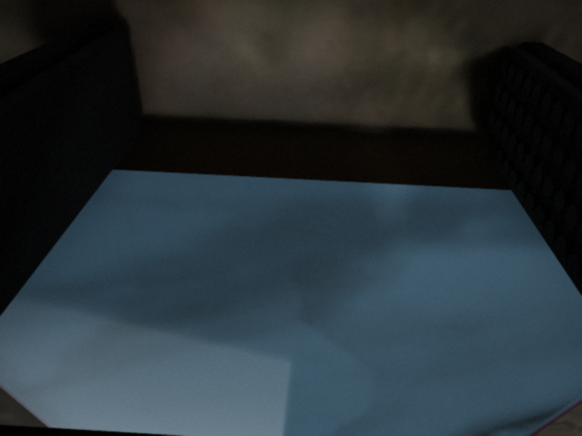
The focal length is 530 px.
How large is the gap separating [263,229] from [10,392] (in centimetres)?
11.1

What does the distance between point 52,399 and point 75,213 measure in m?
0.113

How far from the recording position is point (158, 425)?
0.174m

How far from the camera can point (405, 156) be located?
0.346ft

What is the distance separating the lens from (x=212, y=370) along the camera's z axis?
14.8 cm

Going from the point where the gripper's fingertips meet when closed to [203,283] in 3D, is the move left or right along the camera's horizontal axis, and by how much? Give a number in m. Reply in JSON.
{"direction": "left", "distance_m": 0.025}

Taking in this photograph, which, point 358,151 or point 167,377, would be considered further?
point 167,377

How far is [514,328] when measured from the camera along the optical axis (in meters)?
0.128

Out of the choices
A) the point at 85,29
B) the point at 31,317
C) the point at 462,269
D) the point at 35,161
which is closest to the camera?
the point at 35,161

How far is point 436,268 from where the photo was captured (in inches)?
4.51

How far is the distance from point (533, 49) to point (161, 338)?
0.355ft

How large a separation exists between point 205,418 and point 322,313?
0.221 ft

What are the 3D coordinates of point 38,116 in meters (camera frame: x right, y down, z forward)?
(-0.031, -0.013, 0.066)

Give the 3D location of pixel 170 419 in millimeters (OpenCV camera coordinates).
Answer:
(-39, 65, 171)

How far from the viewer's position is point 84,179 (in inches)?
3.17

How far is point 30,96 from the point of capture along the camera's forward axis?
2.52 inches

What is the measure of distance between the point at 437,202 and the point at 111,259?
71 mm

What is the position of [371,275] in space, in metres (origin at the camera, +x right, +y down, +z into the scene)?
(0.018, 0.013, 0.117)

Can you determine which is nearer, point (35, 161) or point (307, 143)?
point (35, 161)

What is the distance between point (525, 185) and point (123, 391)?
5.09 inches

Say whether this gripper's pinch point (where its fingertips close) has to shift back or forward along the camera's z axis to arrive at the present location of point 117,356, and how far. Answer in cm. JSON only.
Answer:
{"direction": "forward", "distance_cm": 3.6}

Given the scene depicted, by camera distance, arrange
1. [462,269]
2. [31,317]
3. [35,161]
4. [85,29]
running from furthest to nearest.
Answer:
[31,317] → [462,269] → [85,29] → [35,161]

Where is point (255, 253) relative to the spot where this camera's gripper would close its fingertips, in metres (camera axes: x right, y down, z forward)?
(-0.012, 0.037, 0.005)

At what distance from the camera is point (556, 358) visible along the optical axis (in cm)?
13.5

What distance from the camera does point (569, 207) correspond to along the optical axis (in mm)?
69

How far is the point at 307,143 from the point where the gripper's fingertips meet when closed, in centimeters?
1.4

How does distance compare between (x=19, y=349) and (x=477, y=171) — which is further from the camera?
(x=19, y=349)
